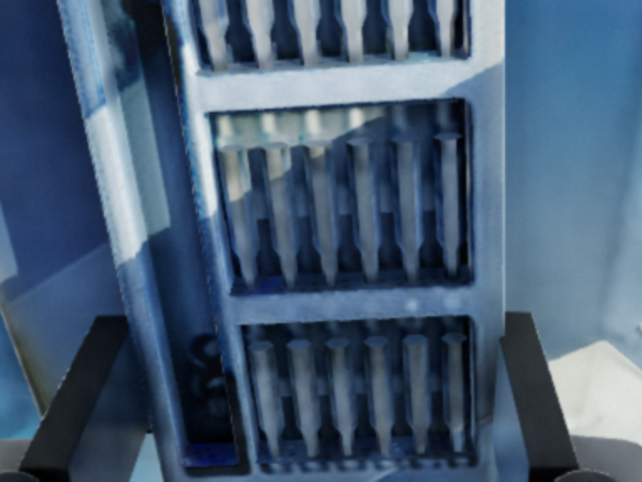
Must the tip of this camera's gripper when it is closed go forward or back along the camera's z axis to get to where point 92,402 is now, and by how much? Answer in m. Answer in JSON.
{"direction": "back", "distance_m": 0.030}

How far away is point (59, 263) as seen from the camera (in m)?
0.17

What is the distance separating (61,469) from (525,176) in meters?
0.10

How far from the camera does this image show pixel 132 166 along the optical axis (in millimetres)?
132

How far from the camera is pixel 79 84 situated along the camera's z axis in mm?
120

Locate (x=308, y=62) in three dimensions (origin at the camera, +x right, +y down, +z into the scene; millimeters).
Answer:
(-2, -25, 118)

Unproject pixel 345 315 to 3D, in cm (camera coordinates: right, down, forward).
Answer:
(0.4, 1.2, 13.3)

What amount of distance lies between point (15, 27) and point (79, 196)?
0.03 metres

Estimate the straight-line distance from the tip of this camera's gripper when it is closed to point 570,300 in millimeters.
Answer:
61

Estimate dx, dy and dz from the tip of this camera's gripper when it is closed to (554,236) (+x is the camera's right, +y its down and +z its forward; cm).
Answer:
(4.9, -2.0, 1.9)

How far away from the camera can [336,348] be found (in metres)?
0.14

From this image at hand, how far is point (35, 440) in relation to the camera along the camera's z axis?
11.5 centimetres

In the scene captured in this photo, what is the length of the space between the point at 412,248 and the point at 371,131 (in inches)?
0.76

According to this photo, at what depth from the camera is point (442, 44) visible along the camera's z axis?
116mm

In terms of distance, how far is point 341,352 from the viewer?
13.8 centimetres

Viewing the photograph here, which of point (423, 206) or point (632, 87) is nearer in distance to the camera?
point (423, 206)

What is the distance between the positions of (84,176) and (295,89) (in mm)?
58

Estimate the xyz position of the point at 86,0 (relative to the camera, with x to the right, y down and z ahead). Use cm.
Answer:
(-3.2, -3.3, 11.6)

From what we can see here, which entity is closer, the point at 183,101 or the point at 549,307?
the point at 183,101

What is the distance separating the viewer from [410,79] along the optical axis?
0.381 feet

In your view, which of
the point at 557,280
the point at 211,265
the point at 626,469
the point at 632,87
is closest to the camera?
the point at 626,469

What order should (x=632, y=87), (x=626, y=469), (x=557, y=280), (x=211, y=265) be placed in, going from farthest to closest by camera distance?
(x=557, y=280) > (x=632, y=87) > (x=211, y=265) > (x=626, y=469)

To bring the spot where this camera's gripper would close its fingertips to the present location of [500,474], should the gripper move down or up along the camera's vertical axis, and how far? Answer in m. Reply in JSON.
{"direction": "down", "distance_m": 0.018}

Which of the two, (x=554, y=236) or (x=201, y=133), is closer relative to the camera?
(x=201, y=133)

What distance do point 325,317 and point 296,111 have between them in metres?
0.03

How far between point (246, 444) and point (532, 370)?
5.2 cm

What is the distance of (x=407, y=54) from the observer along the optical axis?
11.7 centimetres
